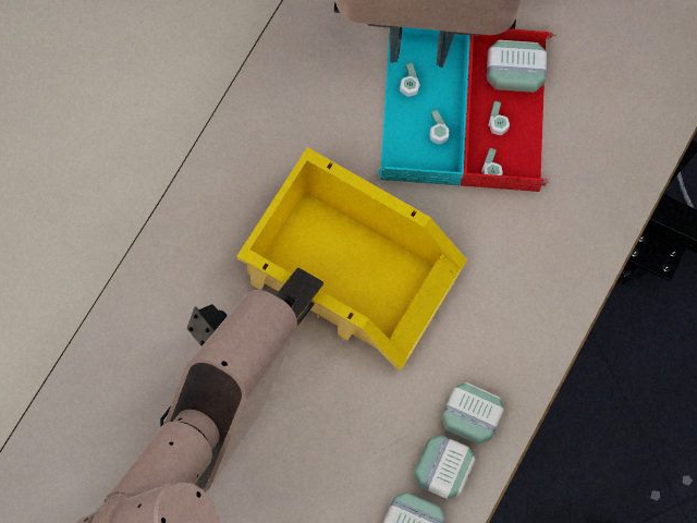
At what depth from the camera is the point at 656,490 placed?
252.9 cm

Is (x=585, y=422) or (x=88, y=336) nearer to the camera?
(x=88, y=336)

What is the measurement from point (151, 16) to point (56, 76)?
104mm

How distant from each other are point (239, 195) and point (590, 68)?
34.5 centimetres

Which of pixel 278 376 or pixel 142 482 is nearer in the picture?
pixel 142 482

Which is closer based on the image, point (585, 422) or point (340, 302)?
point (340, 302)

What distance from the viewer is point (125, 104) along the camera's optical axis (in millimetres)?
1801

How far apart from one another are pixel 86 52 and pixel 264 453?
0.404 meters

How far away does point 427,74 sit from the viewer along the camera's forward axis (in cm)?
181.8

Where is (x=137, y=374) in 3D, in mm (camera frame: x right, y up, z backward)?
(-182, -97, -1726)

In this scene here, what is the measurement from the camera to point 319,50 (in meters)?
1.823

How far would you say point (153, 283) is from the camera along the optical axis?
175.1cm

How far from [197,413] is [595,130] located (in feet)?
1.637

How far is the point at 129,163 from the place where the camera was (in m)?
1.784

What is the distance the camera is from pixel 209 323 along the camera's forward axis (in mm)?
1604

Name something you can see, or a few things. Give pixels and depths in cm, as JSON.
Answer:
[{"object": "closed case", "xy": [477, 404], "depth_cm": 170.7}, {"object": "earbud", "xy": [499, 126], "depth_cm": 179.2}, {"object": "yellow bin", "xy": [383, 298], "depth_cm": 175.1}]

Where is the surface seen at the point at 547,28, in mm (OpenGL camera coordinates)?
(183, 214, -1839)

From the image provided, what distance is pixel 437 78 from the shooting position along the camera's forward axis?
1.818 meters
